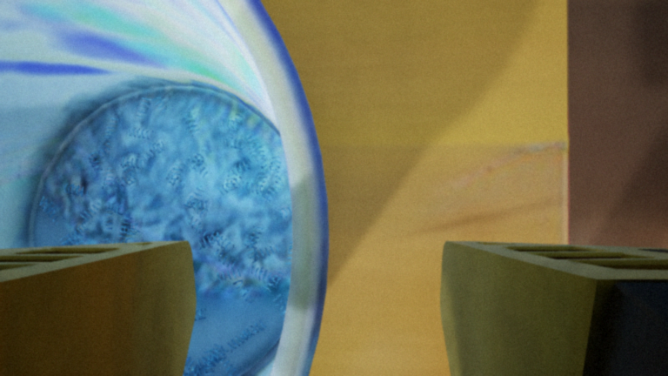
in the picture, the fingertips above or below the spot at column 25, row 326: Above.
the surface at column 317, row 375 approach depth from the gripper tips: 8.9 centimetres.
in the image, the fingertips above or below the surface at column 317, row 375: Above.
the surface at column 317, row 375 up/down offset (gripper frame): Down: 9.4 centimetres.
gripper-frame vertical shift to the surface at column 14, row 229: Down: 4.3 centimetres.
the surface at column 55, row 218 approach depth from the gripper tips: 11.6 centimetres.
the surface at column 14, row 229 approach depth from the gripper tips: 11.4 centimetres.
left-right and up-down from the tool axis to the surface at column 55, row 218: Left: 10.9 centimetres, down: 3.9 centimetres.
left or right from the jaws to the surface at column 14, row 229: Left.
